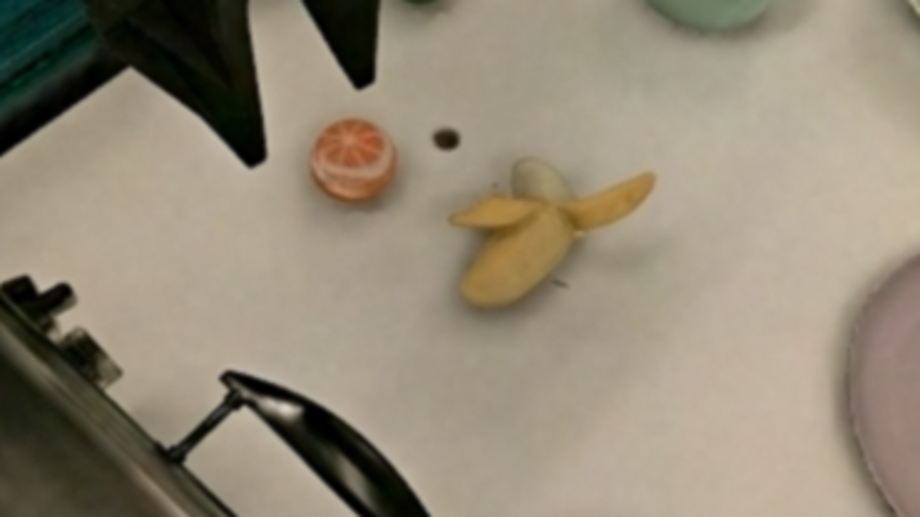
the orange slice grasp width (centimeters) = 5.6
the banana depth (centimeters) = 77.7
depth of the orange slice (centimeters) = 79.6
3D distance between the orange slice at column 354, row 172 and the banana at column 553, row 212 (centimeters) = 13.3
